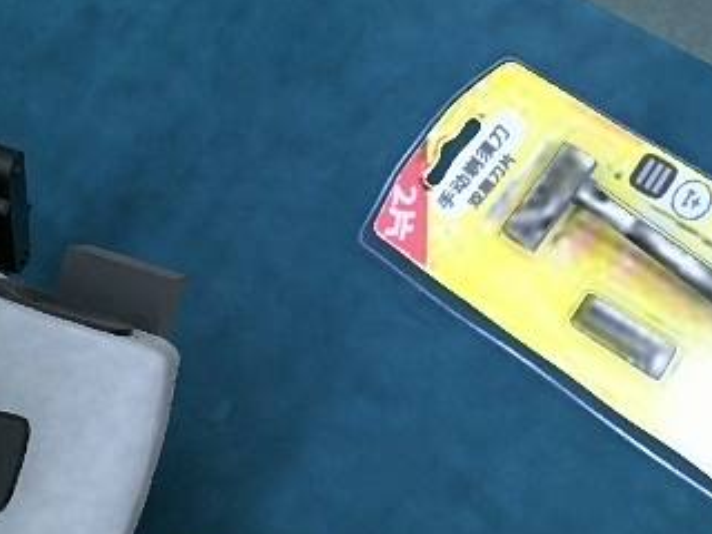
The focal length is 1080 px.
From the look of it, the razor package at 519,210 is 40.6cm from the camera.
From the look of it, pixel 121,377 is 23.5cm from the camera.
Measured from the camera, pixel 701,341 is 39.1cm away.
Depth-wise, pixel 486,176 exceeds pixel 72,528 by 19.5cm.
The z-distance from the camera to pixel 70,457 is 23.3cm.
Measured from the camera, pixel 94,274 is 25.9cm away.
